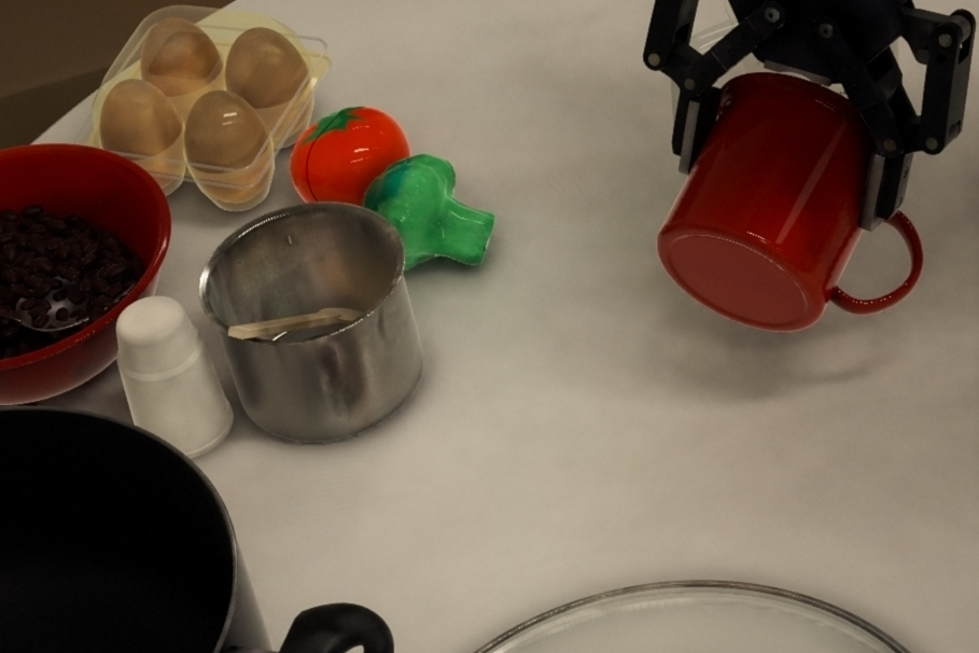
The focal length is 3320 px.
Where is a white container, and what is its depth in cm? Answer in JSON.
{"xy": [182, 406], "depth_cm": 151.8}
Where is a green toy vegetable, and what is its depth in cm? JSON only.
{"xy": [450, 231], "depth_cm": 158.5}
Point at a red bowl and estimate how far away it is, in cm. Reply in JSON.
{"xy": [17, 176], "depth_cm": 164.3}
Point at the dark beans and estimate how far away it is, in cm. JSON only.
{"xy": [15, 264], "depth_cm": 162.7}
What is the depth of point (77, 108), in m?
1.752
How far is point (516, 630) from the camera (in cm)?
140.2
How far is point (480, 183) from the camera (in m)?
1.644
